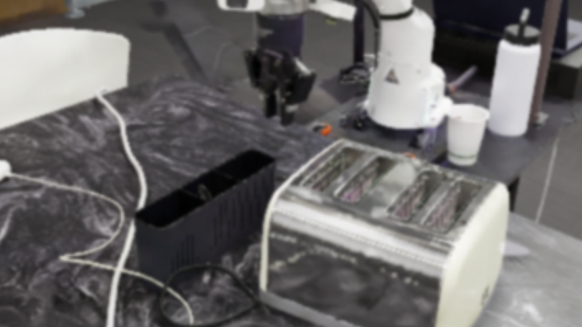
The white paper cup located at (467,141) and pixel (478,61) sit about 0.54m from each other.
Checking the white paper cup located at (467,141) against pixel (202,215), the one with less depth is pixel (202,215).
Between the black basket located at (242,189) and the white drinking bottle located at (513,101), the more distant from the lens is the white drinking bottle.
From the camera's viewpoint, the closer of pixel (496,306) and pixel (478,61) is pixel (496,306).
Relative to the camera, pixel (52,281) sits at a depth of 1.11m.
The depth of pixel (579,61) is 1.94m.
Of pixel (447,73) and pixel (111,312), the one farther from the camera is pixel (447,73).
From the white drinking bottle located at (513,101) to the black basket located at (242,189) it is 0.81m.
